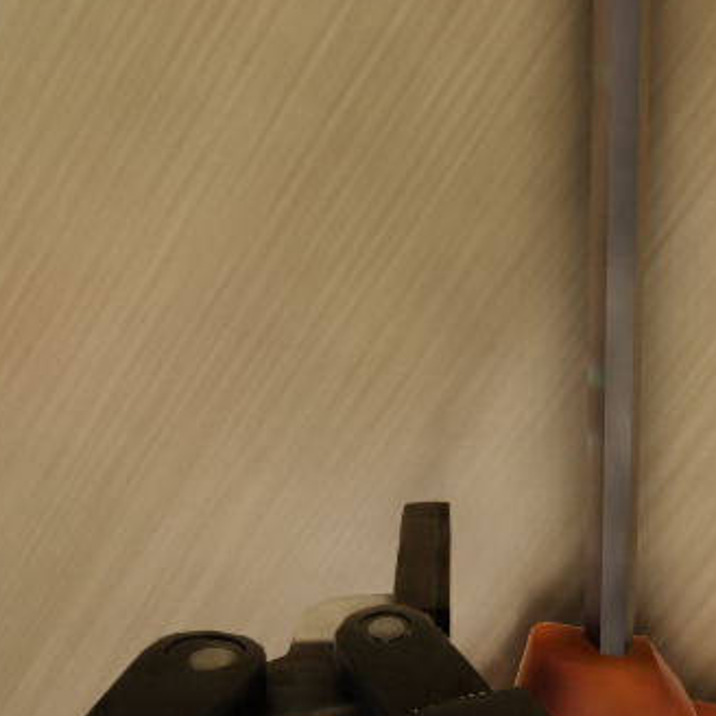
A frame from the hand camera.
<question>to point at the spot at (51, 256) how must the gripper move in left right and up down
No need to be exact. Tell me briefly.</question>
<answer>Slide 9 cm left and 4 cm up.</answer>
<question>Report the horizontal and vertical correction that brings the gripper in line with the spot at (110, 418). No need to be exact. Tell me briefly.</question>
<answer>Move 9 cm left and 2 cm up.</answer>
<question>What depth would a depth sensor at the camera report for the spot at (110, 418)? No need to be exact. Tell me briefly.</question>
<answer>It's roughly 18 cm from the lens.</answer>
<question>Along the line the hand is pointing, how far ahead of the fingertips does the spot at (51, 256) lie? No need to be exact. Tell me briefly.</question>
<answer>Roughly 2 cm.</answer>
